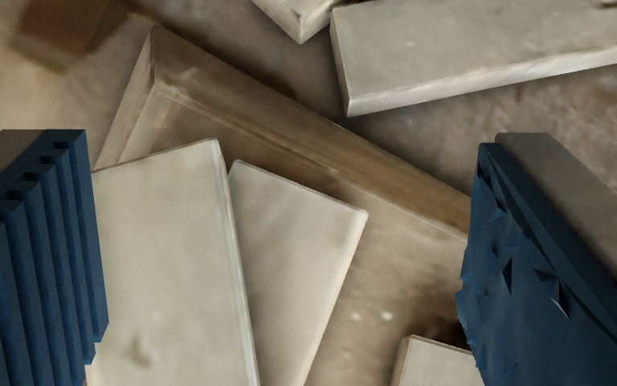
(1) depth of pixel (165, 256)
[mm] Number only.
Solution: 97
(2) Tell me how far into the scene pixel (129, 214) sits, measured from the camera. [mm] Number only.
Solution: 98
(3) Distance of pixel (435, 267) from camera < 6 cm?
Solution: no
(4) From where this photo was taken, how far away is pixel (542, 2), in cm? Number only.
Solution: 14.9
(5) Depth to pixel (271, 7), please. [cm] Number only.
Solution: 15.2
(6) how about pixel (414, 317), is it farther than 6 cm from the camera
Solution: yes
